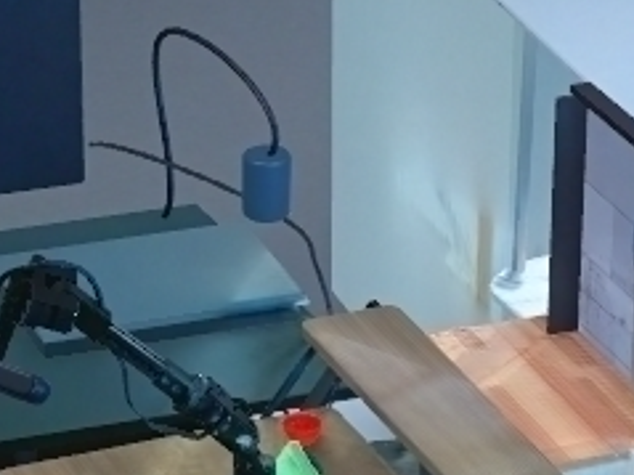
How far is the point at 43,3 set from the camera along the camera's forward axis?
4.683 m

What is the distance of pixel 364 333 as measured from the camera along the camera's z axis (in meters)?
4.229

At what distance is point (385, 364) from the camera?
415.5 centimetres

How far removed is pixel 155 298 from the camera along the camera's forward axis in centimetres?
472.3

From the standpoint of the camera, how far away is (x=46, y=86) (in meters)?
4.732

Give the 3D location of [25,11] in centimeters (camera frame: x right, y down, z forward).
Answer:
(-38.0, -29.3, 467.9)

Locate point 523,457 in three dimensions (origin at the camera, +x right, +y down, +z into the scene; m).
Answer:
(0.228, 0.243, 3.952)

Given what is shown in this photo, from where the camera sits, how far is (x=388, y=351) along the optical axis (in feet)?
13.731

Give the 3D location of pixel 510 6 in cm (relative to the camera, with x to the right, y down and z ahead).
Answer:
(27.3, -32.5, 505.7)

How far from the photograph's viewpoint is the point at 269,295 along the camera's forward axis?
473.1 cm

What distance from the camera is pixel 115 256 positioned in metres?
4.841

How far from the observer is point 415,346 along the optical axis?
419.8 cm
